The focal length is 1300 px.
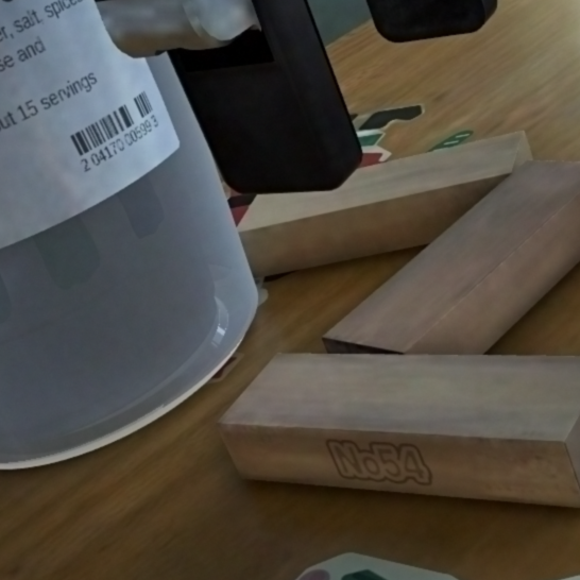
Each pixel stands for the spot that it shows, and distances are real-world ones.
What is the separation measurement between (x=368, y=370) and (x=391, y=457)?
0.024 m

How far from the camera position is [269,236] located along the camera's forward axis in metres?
0.337

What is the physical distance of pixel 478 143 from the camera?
0.331m

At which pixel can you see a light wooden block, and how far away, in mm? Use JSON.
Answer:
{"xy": [570, 418], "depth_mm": 217}

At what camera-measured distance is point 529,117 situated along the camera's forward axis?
373 mm

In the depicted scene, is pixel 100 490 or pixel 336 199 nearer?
pixel 100 490

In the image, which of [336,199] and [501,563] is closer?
[501,563]

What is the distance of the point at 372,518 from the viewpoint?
0.239 meters

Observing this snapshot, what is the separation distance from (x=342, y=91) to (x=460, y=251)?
182 mm

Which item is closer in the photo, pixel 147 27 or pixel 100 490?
pixel 147 27

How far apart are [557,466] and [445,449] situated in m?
0.021

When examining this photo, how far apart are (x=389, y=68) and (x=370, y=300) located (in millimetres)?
196

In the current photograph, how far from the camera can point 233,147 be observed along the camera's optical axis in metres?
0.191

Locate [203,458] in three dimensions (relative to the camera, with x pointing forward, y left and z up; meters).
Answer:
(0.279, 0.018, -0.036)

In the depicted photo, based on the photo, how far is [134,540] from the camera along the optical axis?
0.261 m

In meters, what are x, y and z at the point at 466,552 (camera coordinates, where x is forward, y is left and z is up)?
(0.221, -0.030, -0.045)

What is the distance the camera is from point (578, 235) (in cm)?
28.9

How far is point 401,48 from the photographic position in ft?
1.549
